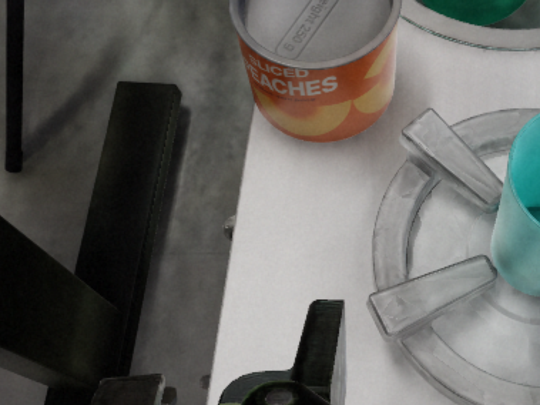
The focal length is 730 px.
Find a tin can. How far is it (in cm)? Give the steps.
Position in the image: (328, 101)
Endpoints: (252, 90), (394, 79)
Size in the image = sqrt((394 - 252)**2 + (90 - 79)**2) = 142 px
Physical size ~ 5.9 cm
Distance = focal length * physical size / size in the image = 730 * 5.9 / 142 = 30.3 cm
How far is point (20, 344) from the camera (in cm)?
51.4
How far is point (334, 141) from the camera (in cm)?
31.7
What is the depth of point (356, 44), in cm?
27.6
